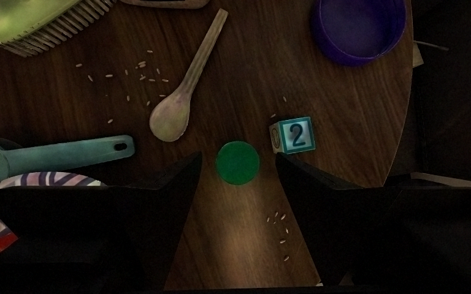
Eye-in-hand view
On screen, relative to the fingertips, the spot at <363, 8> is higher.
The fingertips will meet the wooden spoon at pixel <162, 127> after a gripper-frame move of 7.6cm left, 1.0cm up and 5.0cm forward.
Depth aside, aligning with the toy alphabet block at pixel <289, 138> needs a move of 4.6cm right and 0.7cm up.
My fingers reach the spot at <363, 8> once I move 14.4cm right, 12.5cm up and 11.1cm forward.
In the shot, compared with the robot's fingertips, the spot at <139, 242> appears lower.
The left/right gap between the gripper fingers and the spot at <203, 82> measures 3.4cm left.
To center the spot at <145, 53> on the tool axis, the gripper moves 9.4cm left and 7.8cm up.
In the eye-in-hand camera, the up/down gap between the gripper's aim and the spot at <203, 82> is 5.0cm up.
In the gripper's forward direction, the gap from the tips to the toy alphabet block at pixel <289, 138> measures 2.1cm.
